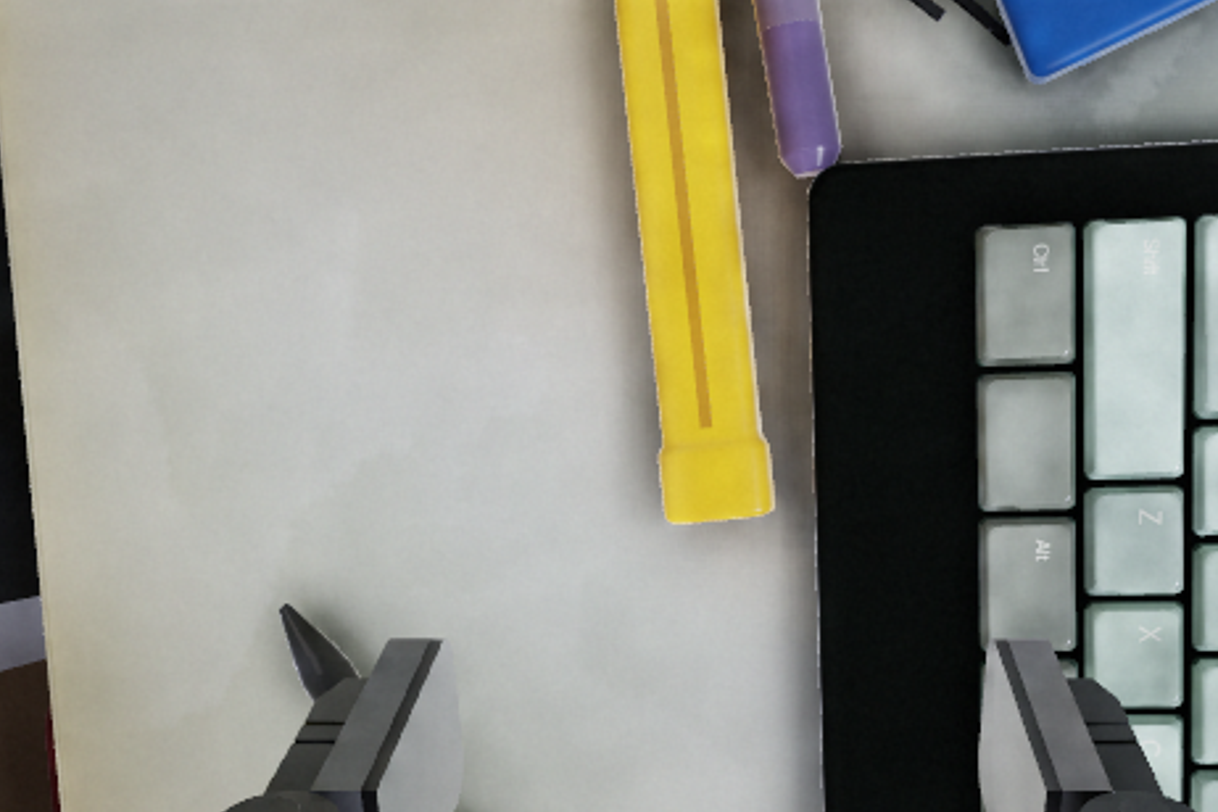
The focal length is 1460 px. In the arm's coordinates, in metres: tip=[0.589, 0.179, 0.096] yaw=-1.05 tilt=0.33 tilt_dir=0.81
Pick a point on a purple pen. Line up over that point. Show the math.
Purple pen: pixel (792, 61)
Going straight down, the gripper lands at: (768, 630)
Offset right in the picture ≈ 0.004 m
Offset up in the picture ≈ 0.090 m
Picture right, in the arm's axes = (cos(yaw), sin(yaw)) = (cos(-1.05), sin(-1.05)) = (0.498, -0.867)
Picture up, in the arm's axes = (-sin(yaw), cos(yaw)) = (0.867, 0.498)
Move = offset right × picture right + offset up × picture up = 0.004 × (0.498, -0.867) + 0.090 × (0.867, 0.498) = (0.080, 0.041) m
Goal = tip + move = (0.589, 0.179) + (0.080, 0.041) = (0.669, 0.220) m
Distance to move = √(0.080² + 0.041²) = 0.090 m
Lined up already (within 0.02 m)? 0.090 ≥ 0.02, so no
